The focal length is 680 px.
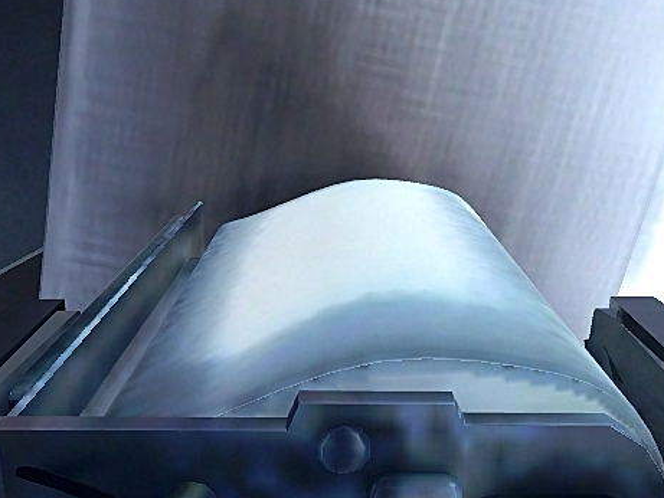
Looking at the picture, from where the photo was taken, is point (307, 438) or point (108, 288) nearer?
point (307, 438)

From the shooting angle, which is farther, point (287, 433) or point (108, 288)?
point (108, 288)

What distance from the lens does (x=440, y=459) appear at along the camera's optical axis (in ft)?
0.149

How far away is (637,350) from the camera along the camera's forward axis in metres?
0.057

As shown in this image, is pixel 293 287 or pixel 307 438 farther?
pixel 293 287

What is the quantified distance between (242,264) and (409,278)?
29 mm

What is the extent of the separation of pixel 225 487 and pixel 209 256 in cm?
5.0

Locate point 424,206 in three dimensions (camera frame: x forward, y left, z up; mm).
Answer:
(91, -12, 6)

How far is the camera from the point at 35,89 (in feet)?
1.692

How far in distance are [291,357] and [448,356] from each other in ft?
0.038

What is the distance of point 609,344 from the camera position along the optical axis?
0.204 feet

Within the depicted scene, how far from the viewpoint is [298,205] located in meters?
0.104

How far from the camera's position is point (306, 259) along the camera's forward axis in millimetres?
73

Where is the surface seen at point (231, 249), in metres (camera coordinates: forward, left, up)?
(0.093, 0.014, 0.000)

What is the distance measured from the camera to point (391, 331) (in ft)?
0.163

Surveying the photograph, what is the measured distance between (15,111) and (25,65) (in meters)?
0.036

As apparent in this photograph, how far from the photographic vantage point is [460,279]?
61 millimetres

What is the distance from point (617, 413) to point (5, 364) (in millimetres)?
46

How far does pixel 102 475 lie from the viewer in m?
0.046

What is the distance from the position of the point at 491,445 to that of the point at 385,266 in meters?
0.023

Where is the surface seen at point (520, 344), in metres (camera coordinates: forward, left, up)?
(0.049, -0.014, -0.007)
